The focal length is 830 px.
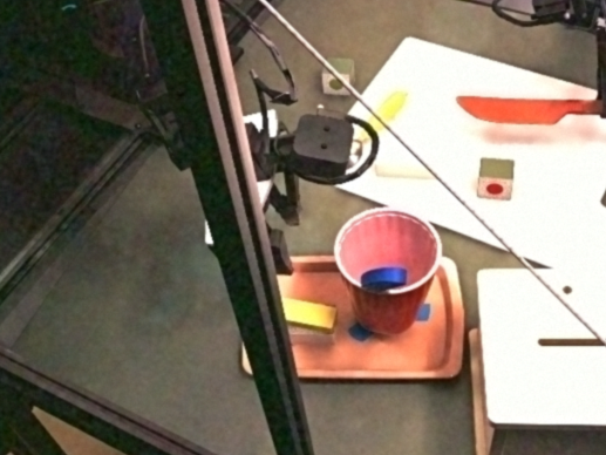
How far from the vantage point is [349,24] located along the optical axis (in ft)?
3.798

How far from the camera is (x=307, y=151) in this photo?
670 mm

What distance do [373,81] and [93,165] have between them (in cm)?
37.3

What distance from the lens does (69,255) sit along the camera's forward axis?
3.121 ft

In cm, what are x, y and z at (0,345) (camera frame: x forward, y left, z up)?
(88.3, 32.4, -12.6)

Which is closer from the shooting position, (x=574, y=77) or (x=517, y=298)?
(x=517, y=298)

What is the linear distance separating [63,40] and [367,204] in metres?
0.462

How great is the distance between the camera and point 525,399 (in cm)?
66.5

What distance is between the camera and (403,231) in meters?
0.814

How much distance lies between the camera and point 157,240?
95.0cm

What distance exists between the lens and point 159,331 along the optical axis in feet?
2.865

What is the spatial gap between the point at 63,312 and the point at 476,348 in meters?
0.442

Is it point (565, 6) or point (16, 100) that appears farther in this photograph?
point (16, 100)

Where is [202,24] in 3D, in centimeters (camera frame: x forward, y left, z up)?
(30.7, 3.7, 7.5)

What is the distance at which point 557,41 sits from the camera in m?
1.092

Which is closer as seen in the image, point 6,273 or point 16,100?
point 6,273

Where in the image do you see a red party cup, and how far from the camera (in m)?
[386, 309], 0.771 m

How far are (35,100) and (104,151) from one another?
133 millimetres
